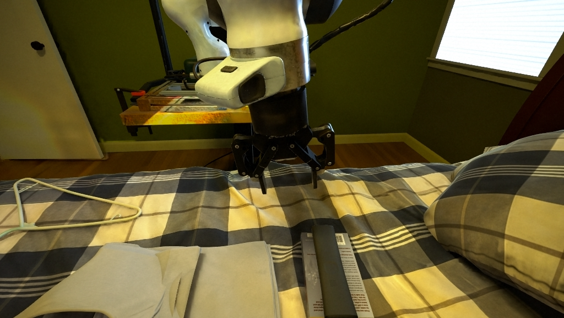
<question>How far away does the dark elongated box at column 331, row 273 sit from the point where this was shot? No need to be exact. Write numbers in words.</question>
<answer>sixteen inches</answer>
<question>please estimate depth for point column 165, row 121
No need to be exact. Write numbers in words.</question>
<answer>twenty-eight inches</answer>
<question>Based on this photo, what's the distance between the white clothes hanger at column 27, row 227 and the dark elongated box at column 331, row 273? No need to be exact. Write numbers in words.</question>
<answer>twenty-seven inches</answer>
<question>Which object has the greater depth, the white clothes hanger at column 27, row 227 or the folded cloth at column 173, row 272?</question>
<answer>the white clothes hanger</answer>
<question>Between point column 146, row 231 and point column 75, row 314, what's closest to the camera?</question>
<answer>point column 75, row 314</answer>
